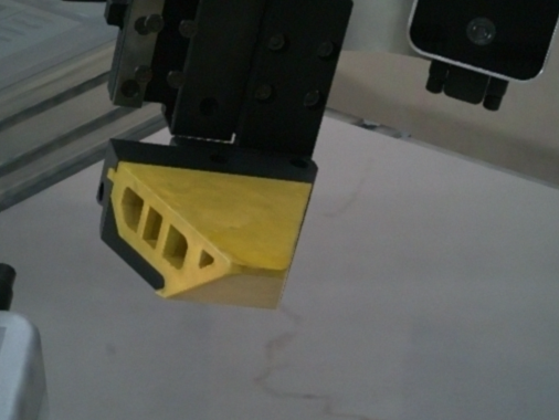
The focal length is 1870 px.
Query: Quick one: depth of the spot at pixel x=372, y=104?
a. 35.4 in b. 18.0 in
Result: a. 35.4 in
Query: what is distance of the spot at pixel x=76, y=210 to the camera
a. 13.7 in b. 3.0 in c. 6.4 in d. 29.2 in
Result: d. 29.2 in
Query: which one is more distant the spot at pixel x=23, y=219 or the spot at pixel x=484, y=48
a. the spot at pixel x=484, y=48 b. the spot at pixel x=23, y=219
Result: b. the spot at pixel x=23, y=219
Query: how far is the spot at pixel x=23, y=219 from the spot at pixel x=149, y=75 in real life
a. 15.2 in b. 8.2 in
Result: b. 8.2 in
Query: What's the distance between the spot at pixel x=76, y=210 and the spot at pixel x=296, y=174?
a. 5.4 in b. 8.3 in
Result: b. 8.3 in
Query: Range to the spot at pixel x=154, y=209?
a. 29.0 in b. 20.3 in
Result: b. 20.3 in
